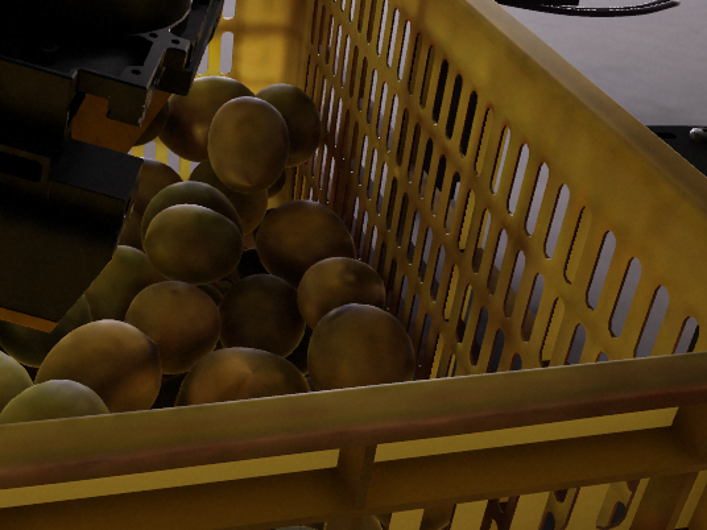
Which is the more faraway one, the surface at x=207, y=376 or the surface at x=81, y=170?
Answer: The surface at x=207, y=376
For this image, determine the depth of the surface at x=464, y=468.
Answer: 23.6 centimeters
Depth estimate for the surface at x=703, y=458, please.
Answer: 25.0 centimeters
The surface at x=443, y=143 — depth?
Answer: 46.1 centimeters
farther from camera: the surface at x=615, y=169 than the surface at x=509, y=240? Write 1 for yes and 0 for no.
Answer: 0
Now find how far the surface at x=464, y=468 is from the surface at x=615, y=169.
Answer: 14.1 centimeters
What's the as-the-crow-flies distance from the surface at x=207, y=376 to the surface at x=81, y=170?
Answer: 24.6 centimeters
